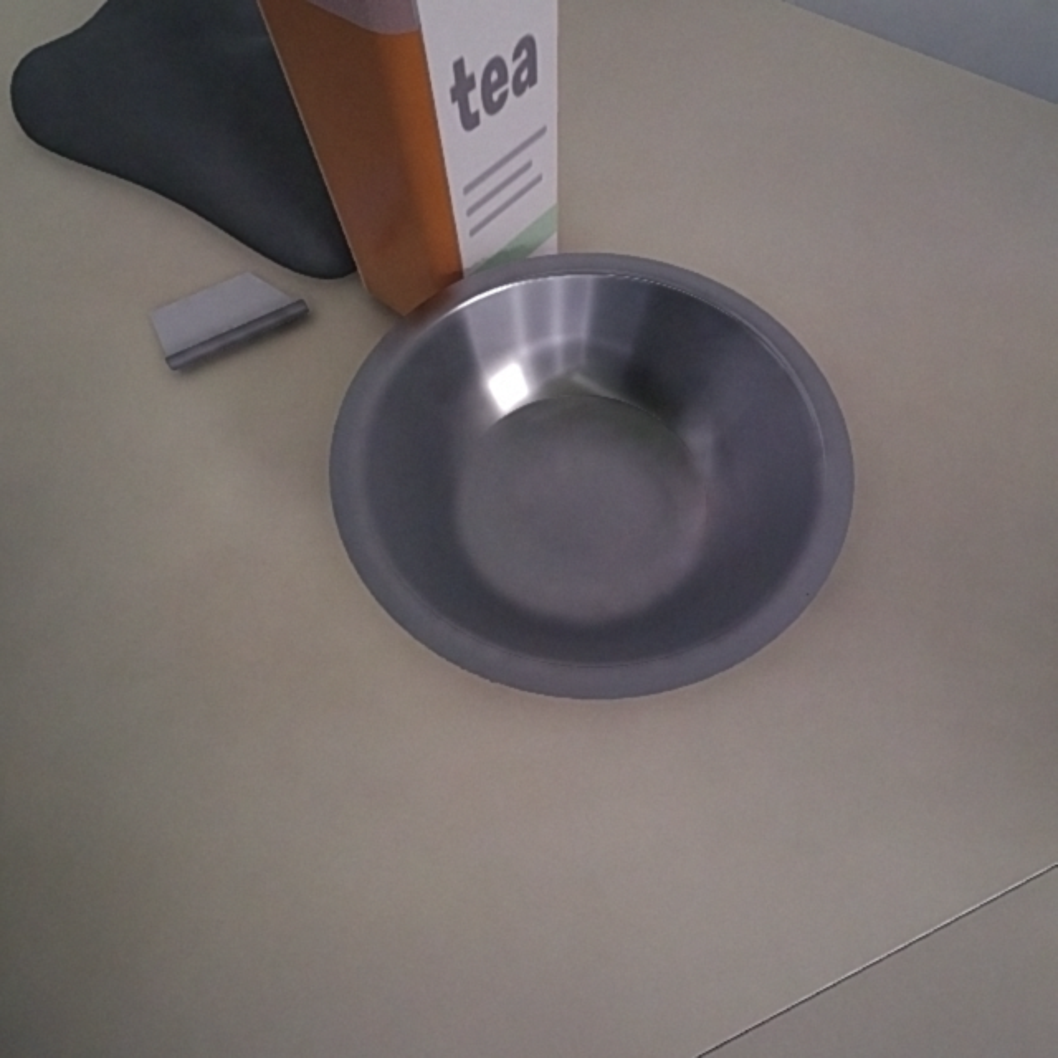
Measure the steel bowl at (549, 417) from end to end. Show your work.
Actual size ≈ 17.0 cm
Edge pixels: (329, 476), (854, 476)
Size in pixels = 854 - 329 = 525 px
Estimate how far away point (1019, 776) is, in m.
0.19
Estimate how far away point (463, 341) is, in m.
0.23
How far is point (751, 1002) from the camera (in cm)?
16.7
